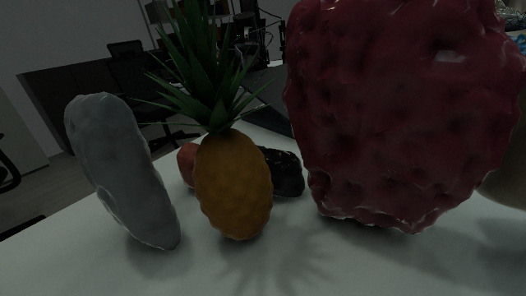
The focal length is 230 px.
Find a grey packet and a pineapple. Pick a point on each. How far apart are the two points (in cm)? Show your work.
Grey packet: pixel (94, 125), depth ≈ 18.3 cm
Pineapple: pixel (223, 159), depth ≈ 19.2 cm
Difference across the image ≈ 10.2 cm
Depth difference = 19.2 - 18.3 = 0.9 cm
Straight-line distance = √(difference across the image² + depth difference²) = √(10.2² + 0.9²) = 10.2 cm
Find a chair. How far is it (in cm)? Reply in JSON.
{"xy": [9, 163], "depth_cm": 135.3}
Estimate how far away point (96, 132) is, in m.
0.18
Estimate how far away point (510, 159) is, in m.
0.16
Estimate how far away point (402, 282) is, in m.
0.18
